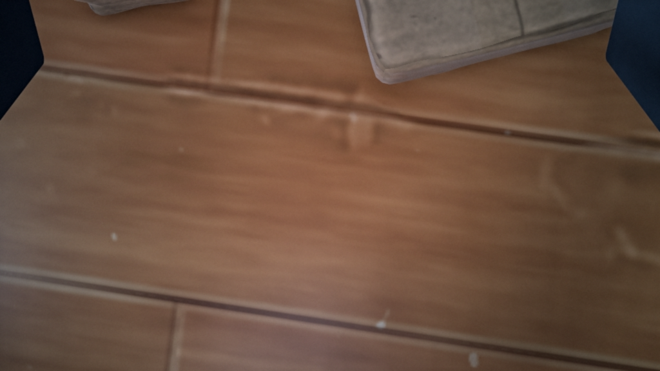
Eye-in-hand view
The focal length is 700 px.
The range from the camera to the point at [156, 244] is 50 cm.
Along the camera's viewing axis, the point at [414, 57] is 38 cm out.
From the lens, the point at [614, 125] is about 48 cm away.
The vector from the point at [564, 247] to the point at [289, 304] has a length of 20 cm.
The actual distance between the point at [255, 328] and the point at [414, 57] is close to 23 cm.
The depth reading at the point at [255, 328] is 50 cm.
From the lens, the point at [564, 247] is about 49 cm away.
